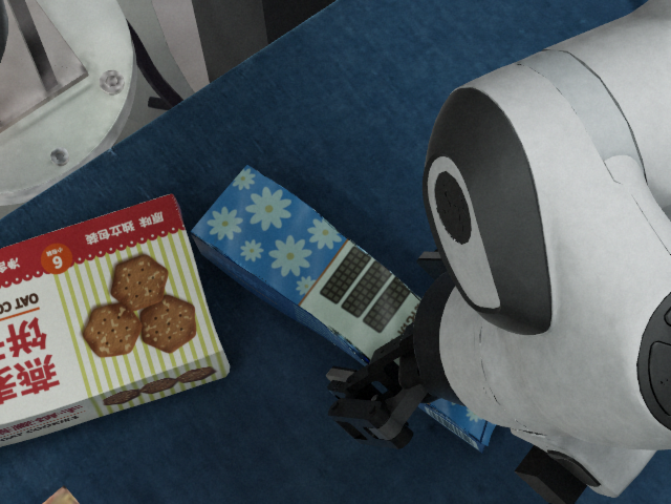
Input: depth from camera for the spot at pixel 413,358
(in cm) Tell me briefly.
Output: I'd estimate 106.5cm.
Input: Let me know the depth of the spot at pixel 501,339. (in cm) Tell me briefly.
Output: Roughly 93.7cm from the viewpoint.
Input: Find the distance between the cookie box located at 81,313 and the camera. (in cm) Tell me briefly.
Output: It's about 116.4cm away.
